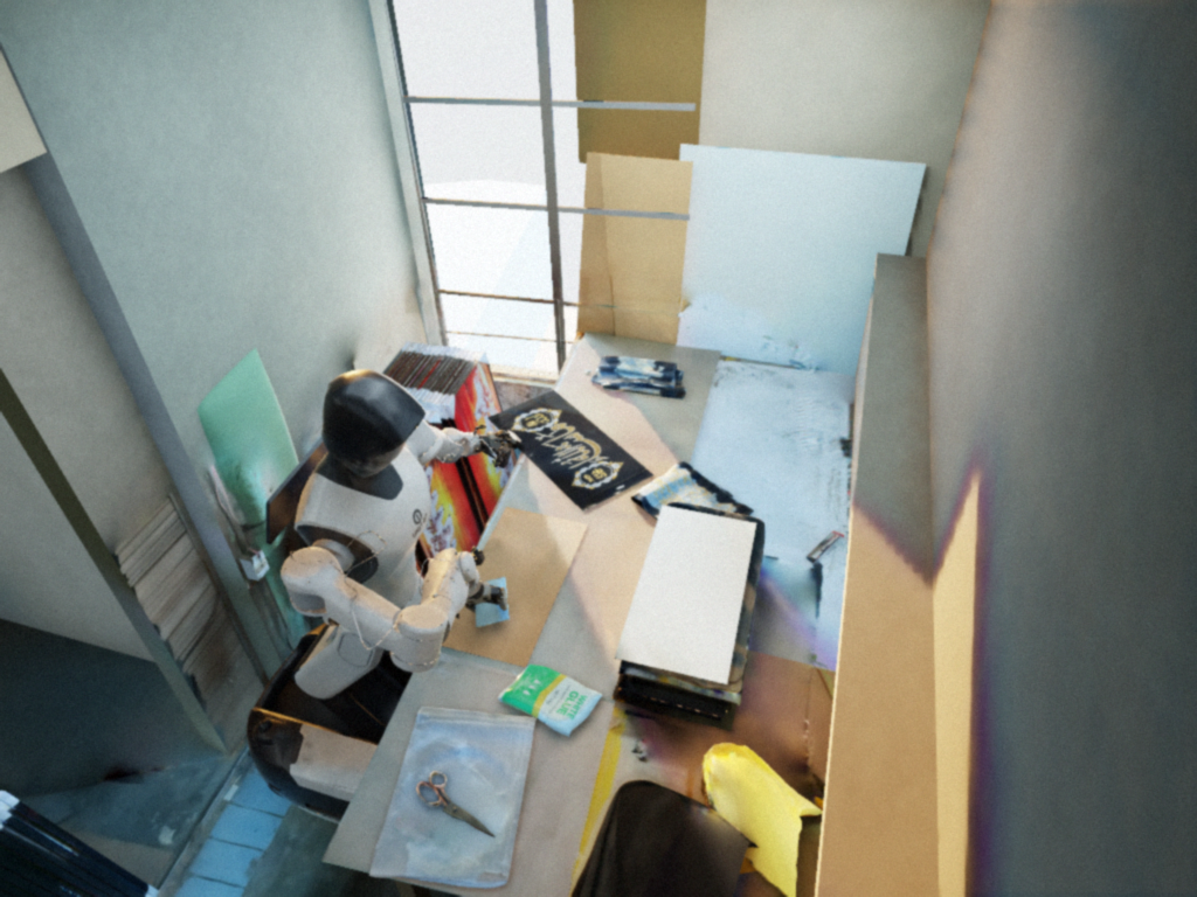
Can you tell me which is farther away, the clear plastic sheet @ [415, 839] or the flat ornamental rectangle @ [553, 444]?
The flat ornamental rectangle.
I'm curious how wide the clear plastic sheet @ [415, 839] is.
0.29 meters.
Edge to edge, how wide is the flat board @ [691, 638]?
0.27 meters.
what depth is the flat board @ [691, 638] at
1.97 meters.
